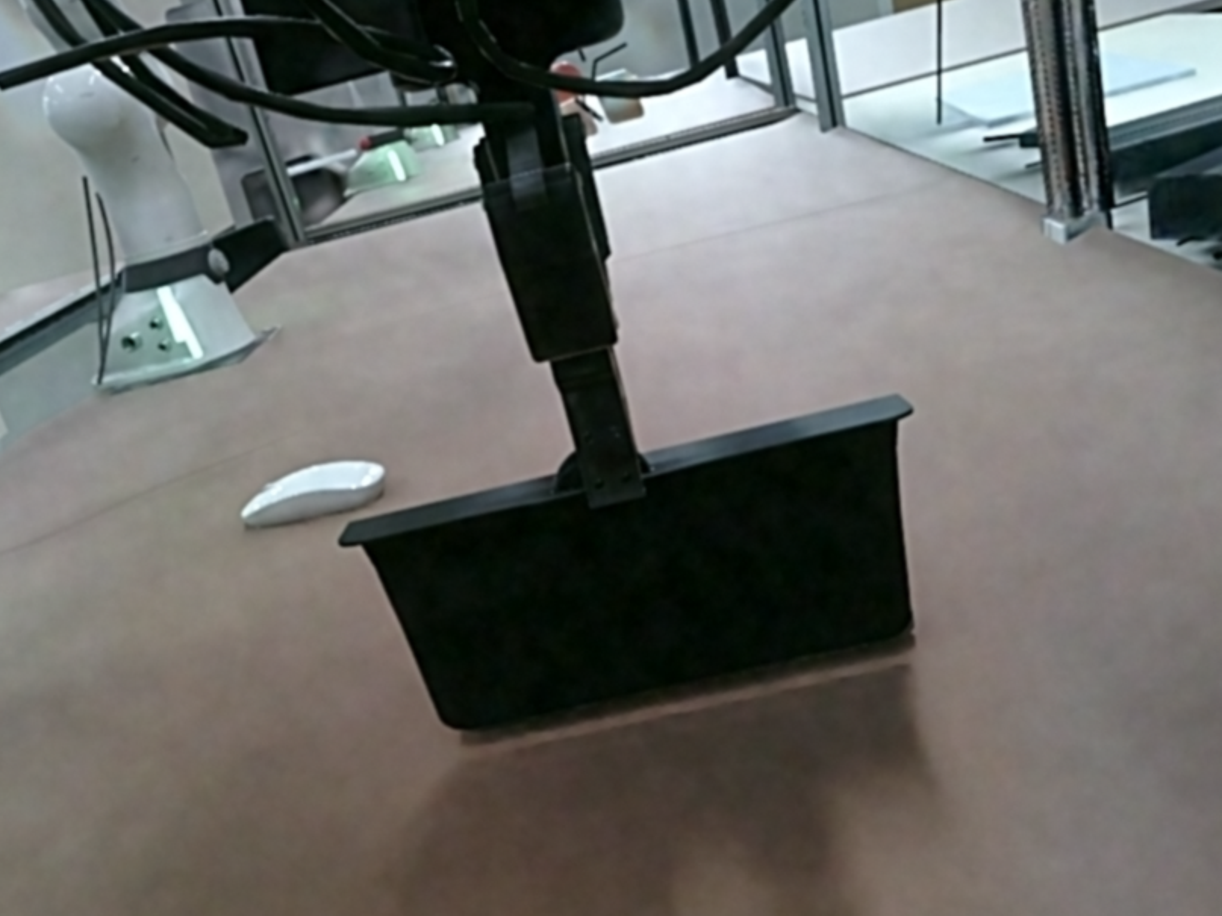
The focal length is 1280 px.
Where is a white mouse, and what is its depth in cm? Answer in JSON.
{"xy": [283, 498], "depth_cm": 95.8}
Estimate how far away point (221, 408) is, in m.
1.42
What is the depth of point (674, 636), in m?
0.55
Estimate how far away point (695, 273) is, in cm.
143.8
